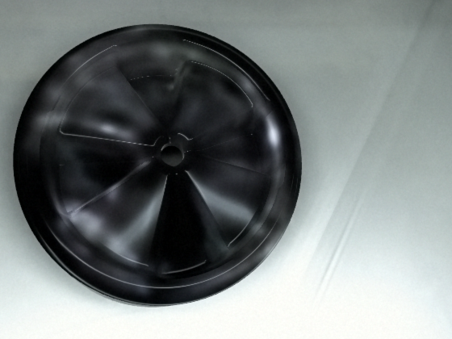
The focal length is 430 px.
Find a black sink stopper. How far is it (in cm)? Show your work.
Pixel: (91, 201)
Edges: (55, 62), (258, 265)
Span in the image = sqrt((258 - 55)^2 + (265 - 62)^2) = 287 px
Real span: about 8.6 cm
Distance = focal length * real span / span in the image = 430 * 8.6 / 287 = 12.9 cm
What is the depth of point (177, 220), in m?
0.139
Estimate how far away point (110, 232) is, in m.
0.127
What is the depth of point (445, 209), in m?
0.200
